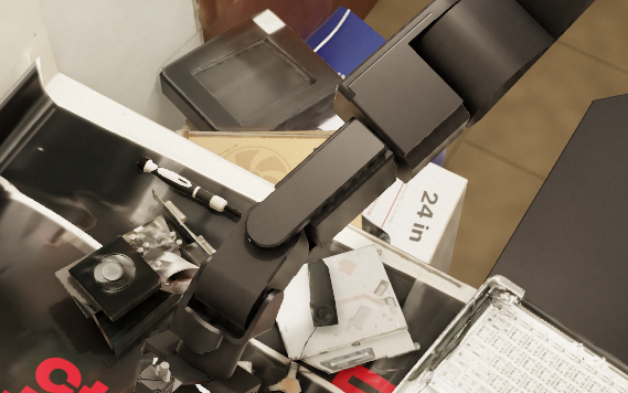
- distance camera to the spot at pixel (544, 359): 4 ft.
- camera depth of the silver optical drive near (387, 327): 4 ft.
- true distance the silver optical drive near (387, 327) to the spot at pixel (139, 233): 1 ft.
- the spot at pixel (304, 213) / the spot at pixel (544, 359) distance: 1 ft.
